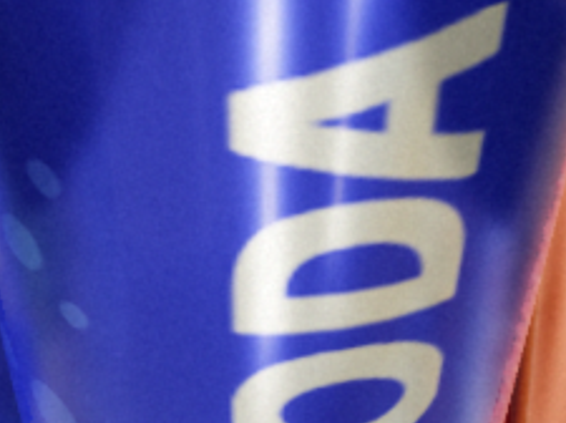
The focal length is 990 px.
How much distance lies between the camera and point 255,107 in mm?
70

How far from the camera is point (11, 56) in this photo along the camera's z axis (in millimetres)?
75

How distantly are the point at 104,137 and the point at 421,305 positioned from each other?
32 millimetres

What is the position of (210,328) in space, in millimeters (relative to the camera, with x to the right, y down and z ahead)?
(-6, 10, 85)

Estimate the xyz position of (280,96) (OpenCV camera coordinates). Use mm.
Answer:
(0, -8, 70)

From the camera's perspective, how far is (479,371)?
0.330 feet

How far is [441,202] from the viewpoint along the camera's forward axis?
0.262ft

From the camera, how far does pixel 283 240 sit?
7.8 centimetres

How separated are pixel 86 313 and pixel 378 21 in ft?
0.130

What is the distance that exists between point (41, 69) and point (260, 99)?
17 millimetres

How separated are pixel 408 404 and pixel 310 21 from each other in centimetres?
4.5

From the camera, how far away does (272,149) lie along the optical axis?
73 mm

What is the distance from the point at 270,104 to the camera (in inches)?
2.76

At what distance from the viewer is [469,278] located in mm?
89

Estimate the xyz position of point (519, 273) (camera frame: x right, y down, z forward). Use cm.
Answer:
(2.3, 0.6, 9.6)

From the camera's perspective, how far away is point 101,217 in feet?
0.264
